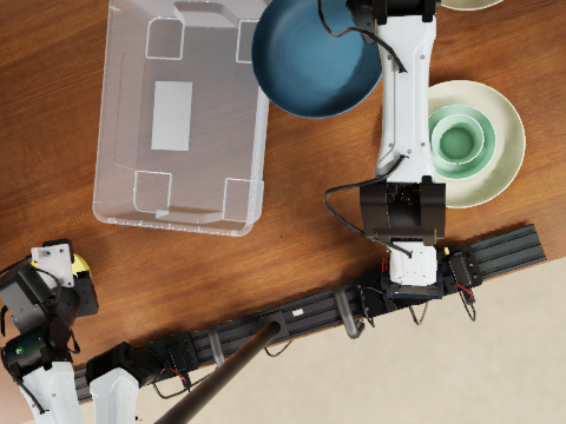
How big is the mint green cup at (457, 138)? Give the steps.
Real size: about 7.7 cm
Edges: (431, 138), (483, 138)
Size in the image = 483 - 431 = 52 px
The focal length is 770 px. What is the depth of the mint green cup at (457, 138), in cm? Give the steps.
Distance from the camera = focal length * real size / size in the image = 770 * 7.7 / 52 = 114.0 cm
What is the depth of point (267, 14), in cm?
112.8
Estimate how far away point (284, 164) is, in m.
1.331
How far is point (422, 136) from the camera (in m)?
0.816
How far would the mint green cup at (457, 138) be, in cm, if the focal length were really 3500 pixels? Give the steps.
Distance from the camera = focal length * real size / size in the image = 3500 * 7.7 / 52 = 518.3 cm
